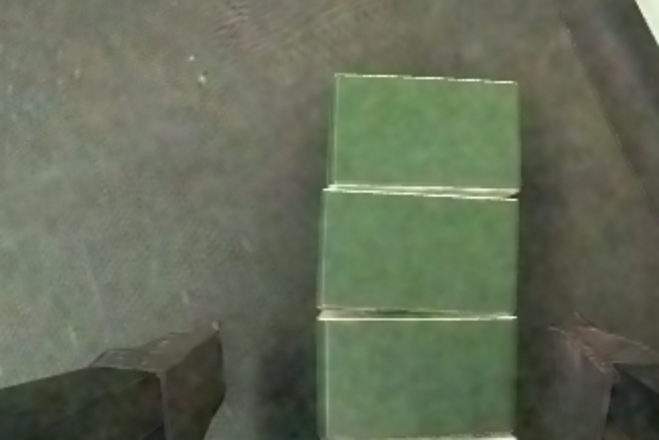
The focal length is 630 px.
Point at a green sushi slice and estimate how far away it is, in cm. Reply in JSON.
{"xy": [457, 266], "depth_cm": 11.1}
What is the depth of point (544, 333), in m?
0.15
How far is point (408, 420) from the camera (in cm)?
10.8
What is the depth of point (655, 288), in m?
0.15
